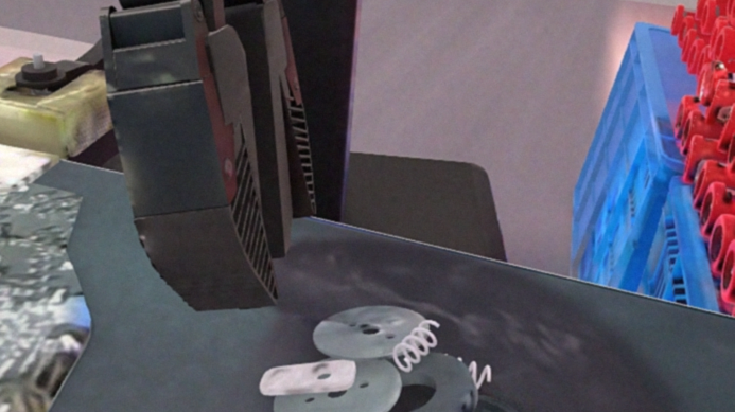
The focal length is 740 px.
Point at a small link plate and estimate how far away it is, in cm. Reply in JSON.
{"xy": [290, 374], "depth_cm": 26.3}
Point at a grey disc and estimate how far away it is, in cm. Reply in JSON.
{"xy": [375, 400], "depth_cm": 24.1}
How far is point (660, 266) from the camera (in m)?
0.844
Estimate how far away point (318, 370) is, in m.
0.261
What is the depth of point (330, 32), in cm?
72.3
